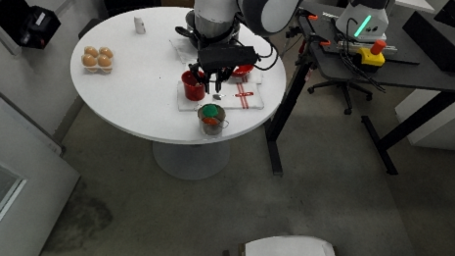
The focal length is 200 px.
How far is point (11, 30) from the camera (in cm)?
92.5
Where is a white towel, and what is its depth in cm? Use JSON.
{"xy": [187, 48], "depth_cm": 94.6}
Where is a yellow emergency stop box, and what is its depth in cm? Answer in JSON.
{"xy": [365, 64], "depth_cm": 74.1}
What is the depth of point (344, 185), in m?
1.538
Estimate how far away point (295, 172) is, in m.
1.521
